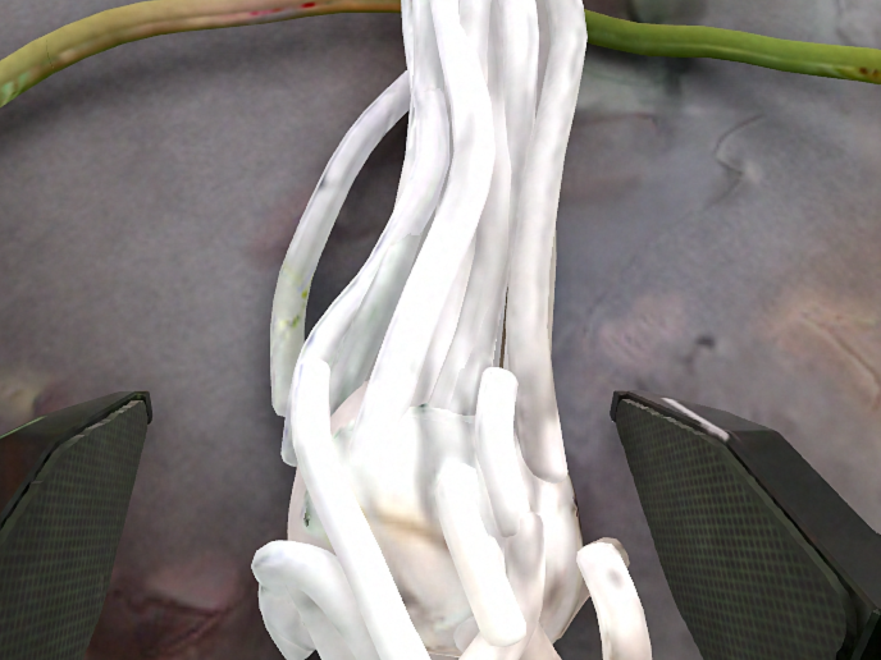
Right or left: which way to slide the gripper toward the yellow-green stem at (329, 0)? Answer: It's left for the yellow-green stem at (329, 0).
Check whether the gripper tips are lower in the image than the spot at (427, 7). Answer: Yes.
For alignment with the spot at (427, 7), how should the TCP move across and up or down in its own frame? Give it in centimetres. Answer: The in-plane displacement from the gripper axis to the spot at (427, 7) amounts to 0.9 cm to the right and 6.1 cm up.
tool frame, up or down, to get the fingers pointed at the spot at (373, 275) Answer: In gripper coordinates, pointing straight at the spot at (373, 275) requires the gripper to move up.
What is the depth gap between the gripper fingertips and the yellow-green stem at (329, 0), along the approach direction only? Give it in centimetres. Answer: Approximately 6.1 cm.
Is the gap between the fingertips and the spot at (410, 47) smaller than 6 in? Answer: yes
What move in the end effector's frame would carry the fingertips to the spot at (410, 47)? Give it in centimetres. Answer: The hand-frame displacement from the fingertips to the spot at (410, 47) is 0.6 cm to the right, 5.4 cm up and 4.6 cm forward.
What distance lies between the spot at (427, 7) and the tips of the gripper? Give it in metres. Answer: Something like 0.077 m.
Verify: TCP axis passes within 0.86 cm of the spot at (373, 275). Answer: no
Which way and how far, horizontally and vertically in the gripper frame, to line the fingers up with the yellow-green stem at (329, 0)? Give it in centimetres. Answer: Shift 1.0 cm to the left and 6.2 cm up.
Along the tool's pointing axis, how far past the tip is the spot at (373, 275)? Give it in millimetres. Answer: 10 mm.
